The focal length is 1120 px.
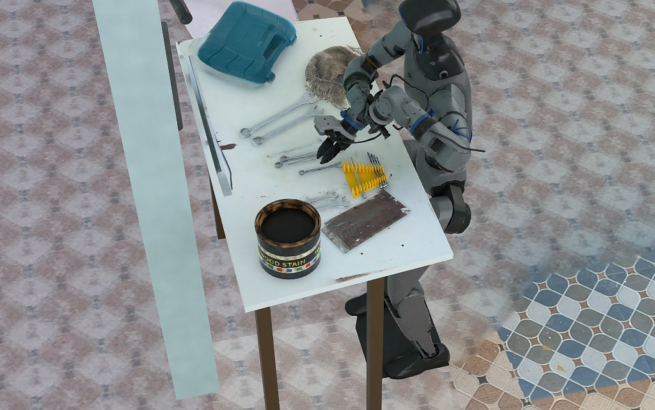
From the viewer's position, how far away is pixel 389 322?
3511 mm

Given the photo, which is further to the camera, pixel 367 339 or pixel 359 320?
pixel 359 320

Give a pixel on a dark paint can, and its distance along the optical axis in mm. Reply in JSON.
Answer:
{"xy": [290, 250], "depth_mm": 2558}

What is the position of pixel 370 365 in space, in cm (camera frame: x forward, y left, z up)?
(301.5, -11.6, -43.2)

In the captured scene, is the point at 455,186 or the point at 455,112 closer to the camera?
the point at 455,112

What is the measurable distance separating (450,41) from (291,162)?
20.46 inches

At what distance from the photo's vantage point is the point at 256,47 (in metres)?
3.11

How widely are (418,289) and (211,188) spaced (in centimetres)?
81.7

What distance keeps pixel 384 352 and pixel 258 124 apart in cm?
86.9

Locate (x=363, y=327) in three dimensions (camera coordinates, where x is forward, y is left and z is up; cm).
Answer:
(350.1, -11.3, -38.1)

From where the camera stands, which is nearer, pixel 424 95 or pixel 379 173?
pixel 424 95

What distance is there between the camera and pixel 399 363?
337.4 centimetres

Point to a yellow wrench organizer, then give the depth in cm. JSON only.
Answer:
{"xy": [368, 173], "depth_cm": 287.4}

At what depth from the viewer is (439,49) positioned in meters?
2.66

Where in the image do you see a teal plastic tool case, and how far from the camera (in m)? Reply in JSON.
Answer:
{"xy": [245, 34], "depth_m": 3.153}

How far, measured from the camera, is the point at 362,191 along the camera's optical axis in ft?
9.24

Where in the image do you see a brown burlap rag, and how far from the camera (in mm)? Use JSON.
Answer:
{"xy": [326, 75], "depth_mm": 3114}

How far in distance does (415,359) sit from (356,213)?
2.489 feet

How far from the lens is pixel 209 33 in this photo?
3233 mm

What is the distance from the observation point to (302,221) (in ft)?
8.62

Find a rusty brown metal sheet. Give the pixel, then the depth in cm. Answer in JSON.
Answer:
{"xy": [386, 209], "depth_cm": 278.1}

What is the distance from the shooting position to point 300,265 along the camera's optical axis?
8.543 feet
